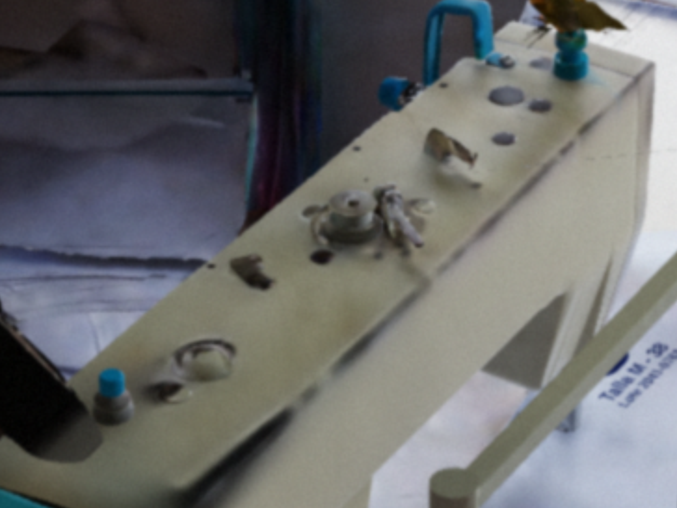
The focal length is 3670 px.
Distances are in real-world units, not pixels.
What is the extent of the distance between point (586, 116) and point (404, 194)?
0.11 meters

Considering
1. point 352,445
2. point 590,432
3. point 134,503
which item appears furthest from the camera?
point 590,432

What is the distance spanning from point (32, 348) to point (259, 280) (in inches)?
15.02

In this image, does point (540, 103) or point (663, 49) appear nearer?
point (540, 103)

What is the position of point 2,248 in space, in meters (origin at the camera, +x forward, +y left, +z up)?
(2.615, 0.239, 0.004)

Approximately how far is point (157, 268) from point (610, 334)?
4.443 ft

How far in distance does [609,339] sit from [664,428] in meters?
0.71

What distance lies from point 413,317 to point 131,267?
932 mm

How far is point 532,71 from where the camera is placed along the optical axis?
5.949 ft

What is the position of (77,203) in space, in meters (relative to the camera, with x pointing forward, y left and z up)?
(2.612, 0.186, 0.036)

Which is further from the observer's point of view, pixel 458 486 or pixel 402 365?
pixel 402 365

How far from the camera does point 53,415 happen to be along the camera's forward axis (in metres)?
1.29

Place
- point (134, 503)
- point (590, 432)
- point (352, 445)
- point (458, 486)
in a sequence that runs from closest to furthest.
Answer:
1. point (458, 486)
2. point (134, 503)
3. point (352, 445)
4. point (590, 432)

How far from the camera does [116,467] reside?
1.55 m

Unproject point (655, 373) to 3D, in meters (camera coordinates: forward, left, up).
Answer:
(1.979, -0.171, -0.064)

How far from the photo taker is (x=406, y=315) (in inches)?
65.13

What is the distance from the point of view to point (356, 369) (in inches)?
64.03

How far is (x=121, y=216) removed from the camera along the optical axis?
8.518 ft

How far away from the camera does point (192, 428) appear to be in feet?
5.16

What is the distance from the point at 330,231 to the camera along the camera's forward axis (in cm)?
169.3

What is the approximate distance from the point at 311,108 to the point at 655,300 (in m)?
1.45

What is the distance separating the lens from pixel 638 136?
5.996 ft

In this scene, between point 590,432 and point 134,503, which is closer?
point 134,503
